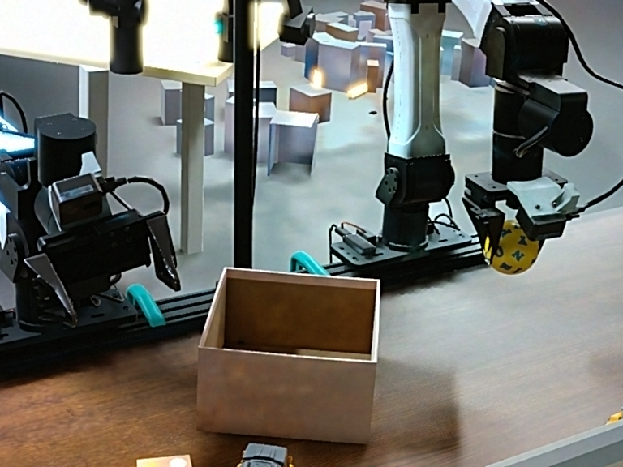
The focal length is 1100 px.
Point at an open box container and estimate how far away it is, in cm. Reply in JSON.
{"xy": [287, 359], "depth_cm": 112.3}
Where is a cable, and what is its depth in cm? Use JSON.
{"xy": [257, 22], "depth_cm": 129.0}
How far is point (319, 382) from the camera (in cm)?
113.4
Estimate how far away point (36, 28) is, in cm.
253.2
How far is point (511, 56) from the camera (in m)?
1.17
